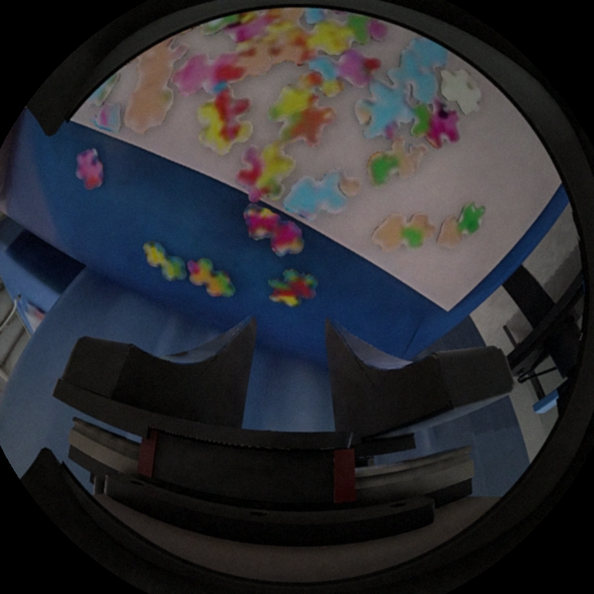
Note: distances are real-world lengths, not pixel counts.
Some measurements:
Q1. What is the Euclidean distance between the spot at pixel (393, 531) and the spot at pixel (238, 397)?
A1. 10.2 cm.

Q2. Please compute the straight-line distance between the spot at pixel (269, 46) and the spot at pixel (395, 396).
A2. 14.9 cm.

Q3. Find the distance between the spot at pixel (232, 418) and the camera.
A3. 9.5 cm.

